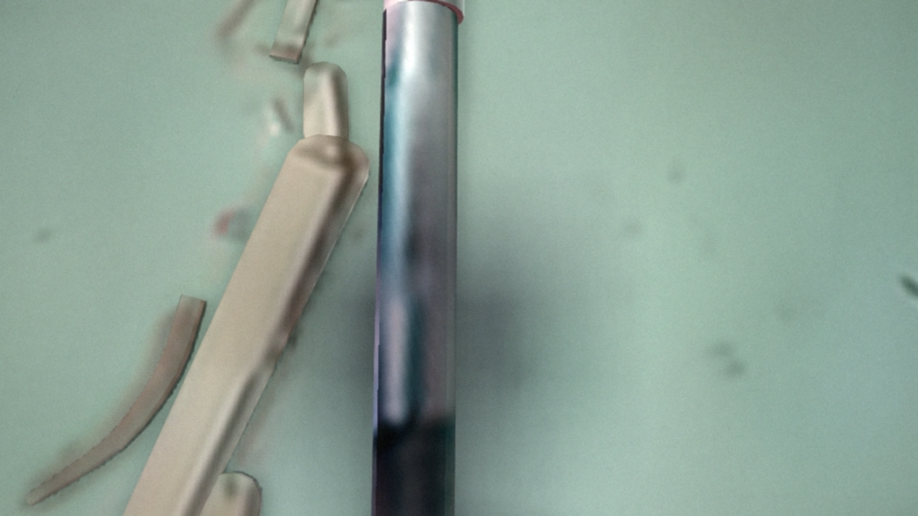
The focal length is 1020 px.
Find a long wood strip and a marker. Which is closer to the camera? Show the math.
Long wood strip: pixel (184, 460), depth ≈ 16.3 cm
Marker: pixel (412, 328), depth ≈ 11.3 cm
Compare the depths: 11.3 < 16.3
Closer to the camera: marker
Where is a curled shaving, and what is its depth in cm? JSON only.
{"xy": [184, 325], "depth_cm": 16.7}
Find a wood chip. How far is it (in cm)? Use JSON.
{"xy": [325, 117], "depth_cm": 17.7}
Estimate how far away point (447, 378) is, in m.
0.114
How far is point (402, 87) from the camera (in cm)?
12.0
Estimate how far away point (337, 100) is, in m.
0.178
